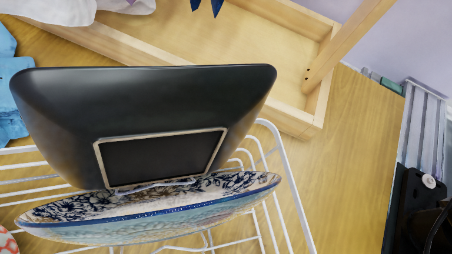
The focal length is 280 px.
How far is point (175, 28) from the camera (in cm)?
48.5
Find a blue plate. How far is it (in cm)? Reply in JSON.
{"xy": [195, 204], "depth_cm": 16.1}
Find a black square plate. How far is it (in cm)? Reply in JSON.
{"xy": [145, 107], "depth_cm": 19.5}
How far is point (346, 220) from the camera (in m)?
0.416
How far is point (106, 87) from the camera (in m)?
0.181
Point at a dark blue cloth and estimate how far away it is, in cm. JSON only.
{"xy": [216, 9], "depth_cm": 31.9}
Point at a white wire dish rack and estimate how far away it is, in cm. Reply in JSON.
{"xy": [313, 250], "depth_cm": 26.5}
